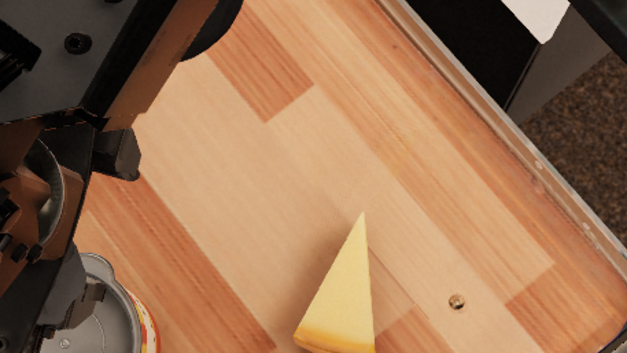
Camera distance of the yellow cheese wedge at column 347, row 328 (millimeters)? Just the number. 420
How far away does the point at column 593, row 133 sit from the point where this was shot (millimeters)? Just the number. 1018
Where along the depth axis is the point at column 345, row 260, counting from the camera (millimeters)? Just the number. 426
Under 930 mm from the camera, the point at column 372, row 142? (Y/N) Y
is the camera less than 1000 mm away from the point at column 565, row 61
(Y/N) Y
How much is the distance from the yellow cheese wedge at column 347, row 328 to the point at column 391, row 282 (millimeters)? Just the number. 48
